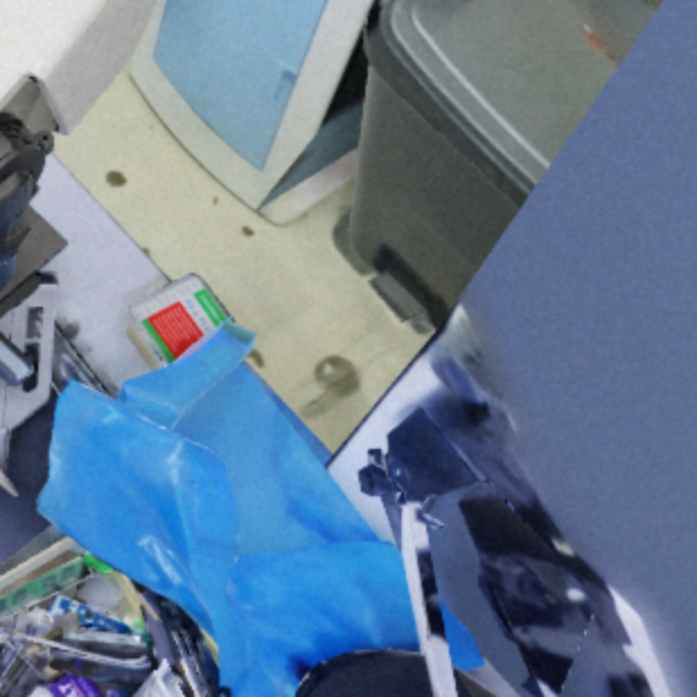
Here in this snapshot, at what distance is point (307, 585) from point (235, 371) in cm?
17.8

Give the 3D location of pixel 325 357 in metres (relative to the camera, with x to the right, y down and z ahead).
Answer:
(-0.029, 0.012, 1.960)

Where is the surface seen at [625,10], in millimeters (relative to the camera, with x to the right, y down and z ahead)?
(290, -354, 1685)

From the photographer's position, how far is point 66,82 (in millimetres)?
767

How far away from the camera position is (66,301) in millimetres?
1044

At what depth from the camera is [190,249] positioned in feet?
6.493

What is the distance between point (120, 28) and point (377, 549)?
0.365 m

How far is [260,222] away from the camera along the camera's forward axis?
202.5 cm

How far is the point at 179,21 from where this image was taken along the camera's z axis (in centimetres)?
188.8

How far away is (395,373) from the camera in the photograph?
197.6 cm

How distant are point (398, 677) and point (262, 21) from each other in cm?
102.9

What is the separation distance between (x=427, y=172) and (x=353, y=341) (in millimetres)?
344

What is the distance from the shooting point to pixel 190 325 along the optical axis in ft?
3.360

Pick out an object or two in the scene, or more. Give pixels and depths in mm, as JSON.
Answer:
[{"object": "blue plastic bag", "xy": [118, 481], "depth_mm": 860}]

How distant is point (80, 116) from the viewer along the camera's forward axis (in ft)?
2.673
